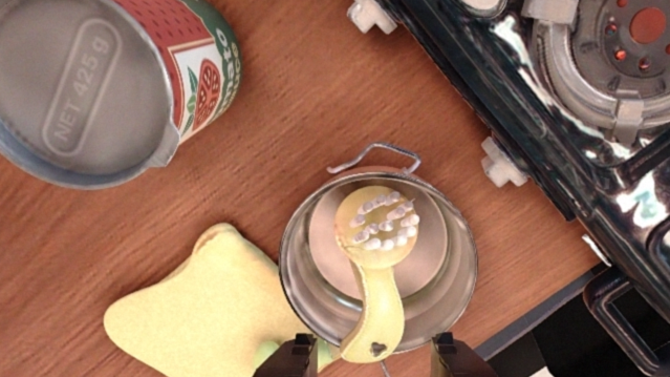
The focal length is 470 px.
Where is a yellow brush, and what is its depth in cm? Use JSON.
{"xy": [383, 211], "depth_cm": 23.1}
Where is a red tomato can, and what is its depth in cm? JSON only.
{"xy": [155, 50], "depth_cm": 14.2}
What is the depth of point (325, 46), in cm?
22.0
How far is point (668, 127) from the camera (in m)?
0.192
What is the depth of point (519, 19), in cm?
17.7
